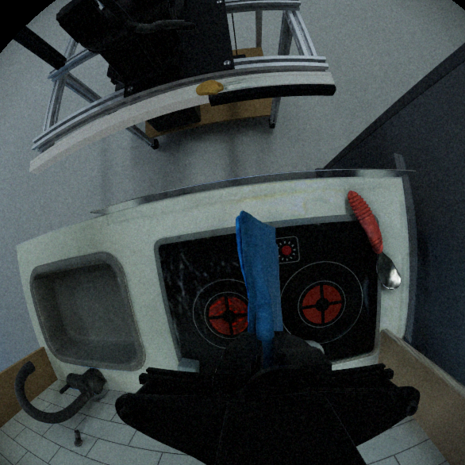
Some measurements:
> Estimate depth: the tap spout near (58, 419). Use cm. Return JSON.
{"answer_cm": 17.2}
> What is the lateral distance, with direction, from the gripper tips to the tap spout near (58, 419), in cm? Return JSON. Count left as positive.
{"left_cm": 27.3}
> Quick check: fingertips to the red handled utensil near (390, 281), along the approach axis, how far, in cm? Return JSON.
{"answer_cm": 13.7}
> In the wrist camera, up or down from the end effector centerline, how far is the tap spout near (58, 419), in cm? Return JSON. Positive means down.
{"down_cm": 16.2}
